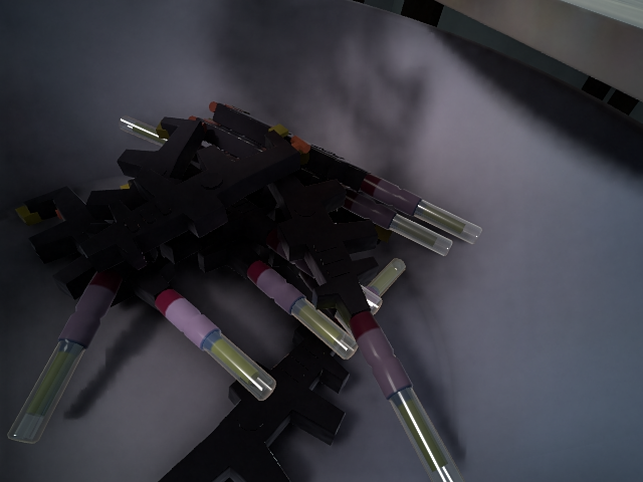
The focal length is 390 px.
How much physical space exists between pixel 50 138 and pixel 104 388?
14.9cm

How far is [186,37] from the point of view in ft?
0.774

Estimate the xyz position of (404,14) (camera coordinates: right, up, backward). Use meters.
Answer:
(0.150, 0.409, -0.710)

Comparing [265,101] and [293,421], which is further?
[265,101]

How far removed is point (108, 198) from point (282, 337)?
0.106 meters

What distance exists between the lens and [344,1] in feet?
0.755

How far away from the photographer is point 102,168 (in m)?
0.242

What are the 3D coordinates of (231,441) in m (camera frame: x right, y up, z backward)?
(-0.031, -0.069, -0.135)

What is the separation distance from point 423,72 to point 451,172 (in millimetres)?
59

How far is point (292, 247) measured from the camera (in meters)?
0.170

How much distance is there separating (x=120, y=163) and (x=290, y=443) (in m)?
0.159

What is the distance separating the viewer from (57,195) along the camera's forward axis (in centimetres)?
21.1

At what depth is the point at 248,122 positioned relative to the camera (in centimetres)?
22.9

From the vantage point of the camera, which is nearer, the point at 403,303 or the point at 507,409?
the point at 507,409

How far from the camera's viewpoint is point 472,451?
0.478ft

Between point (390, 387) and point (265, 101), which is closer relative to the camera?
point (390, 387)

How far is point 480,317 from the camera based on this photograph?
0.595ft
